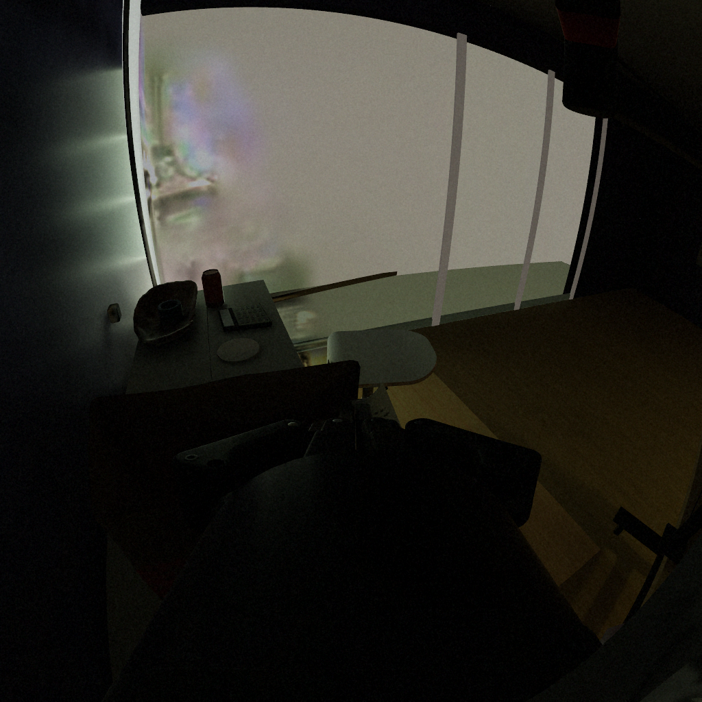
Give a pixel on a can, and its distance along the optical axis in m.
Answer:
[212,297], 1.115 m

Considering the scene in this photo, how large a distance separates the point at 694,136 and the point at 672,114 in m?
0.04

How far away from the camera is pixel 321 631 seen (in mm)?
24

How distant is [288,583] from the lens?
31 mm

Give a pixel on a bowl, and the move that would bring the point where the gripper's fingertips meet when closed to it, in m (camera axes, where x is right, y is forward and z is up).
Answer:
(148,323), offset (-0.639, 0.809, 0.124)

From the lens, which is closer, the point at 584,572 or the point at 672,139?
the point at 672,139

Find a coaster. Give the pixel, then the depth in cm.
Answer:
[230,350], 91.7 cm

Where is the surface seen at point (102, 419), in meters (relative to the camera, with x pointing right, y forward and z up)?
(-0.134, 0.159, -0.037)

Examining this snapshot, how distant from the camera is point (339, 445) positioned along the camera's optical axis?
11.5 centimetres

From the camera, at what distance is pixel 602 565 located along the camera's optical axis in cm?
105.1

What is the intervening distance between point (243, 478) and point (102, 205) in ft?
3.41

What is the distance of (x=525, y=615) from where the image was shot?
0.085 feet

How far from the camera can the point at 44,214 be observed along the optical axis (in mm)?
436

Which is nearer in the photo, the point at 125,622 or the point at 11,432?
the point at 11,432

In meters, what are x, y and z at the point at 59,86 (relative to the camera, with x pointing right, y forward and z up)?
(-0.587, 0.409, 0.533)

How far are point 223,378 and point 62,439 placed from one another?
1.429 feet

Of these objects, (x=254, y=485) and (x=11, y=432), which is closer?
(x=254, y=485)

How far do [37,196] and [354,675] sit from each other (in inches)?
27.94

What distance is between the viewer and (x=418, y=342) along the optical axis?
1.39m

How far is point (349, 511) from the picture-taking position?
1.73 inches

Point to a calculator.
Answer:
[247,319]
